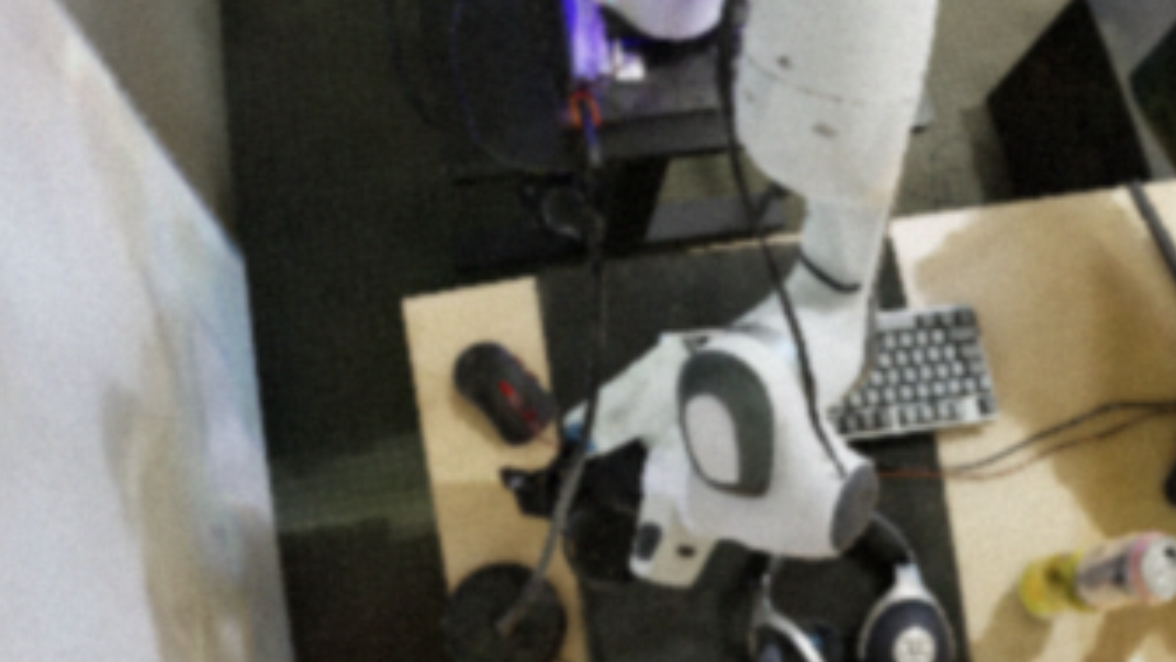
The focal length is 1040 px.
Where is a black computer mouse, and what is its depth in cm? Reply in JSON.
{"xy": [530, 415], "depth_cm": 103.3}
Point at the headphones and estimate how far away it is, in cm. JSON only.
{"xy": [894, 646], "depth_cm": 93.1}
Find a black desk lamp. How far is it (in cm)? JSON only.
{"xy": [509, 642], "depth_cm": 98.8}
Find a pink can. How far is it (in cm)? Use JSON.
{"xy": [1163, 555], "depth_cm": 76.2}
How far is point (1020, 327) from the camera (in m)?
1.054
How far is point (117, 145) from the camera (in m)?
1.232
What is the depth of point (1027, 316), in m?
1.056
